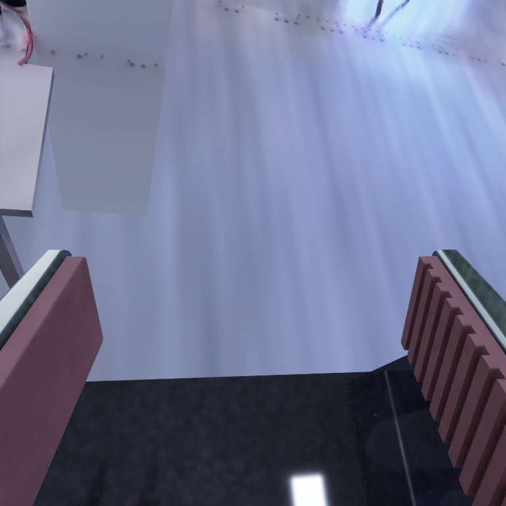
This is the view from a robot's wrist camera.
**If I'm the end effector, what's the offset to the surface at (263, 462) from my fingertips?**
0.8 centimetres right, 26.8 centimetres down, 15.0 centimetres forward.

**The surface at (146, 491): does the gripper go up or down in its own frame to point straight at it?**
Down.

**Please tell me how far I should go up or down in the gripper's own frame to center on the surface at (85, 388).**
21.1 centimetres down.

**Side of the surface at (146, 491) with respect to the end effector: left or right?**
Left.

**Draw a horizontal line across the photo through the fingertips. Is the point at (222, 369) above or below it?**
Below.

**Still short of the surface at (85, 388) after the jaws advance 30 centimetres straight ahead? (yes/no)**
No.

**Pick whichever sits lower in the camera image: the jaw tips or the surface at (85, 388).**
The surface at (85, 388).

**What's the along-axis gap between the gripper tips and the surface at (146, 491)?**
12.1 centimetres.

